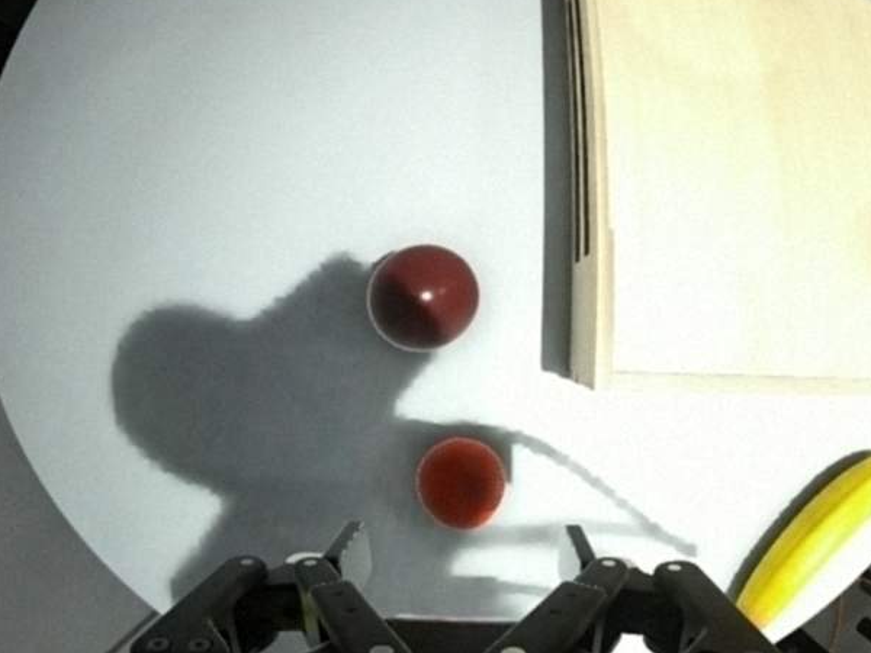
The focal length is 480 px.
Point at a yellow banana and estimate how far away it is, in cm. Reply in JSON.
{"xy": [768, 594], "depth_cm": 23.8}
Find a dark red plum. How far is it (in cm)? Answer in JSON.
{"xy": [421, 309], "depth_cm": 20.5}
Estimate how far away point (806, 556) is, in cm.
23.2
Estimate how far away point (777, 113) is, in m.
0.195
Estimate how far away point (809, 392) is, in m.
0.205
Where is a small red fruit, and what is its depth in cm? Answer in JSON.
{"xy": [468, 494], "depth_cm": 21.8}
